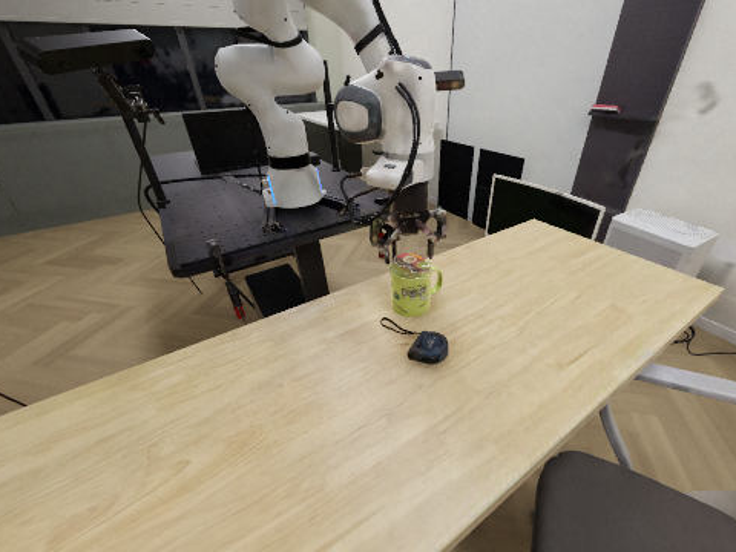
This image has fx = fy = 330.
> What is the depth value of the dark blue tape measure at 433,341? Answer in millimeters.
Around 567 mm
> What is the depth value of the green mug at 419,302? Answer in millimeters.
Around 659 mm
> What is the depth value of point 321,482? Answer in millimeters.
Around 421 mm
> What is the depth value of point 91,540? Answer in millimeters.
Around 398 mm
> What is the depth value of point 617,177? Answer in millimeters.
Around 1604 mm
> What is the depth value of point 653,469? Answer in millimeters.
Around 977 mm
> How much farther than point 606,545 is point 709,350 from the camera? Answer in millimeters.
Around 840 mm
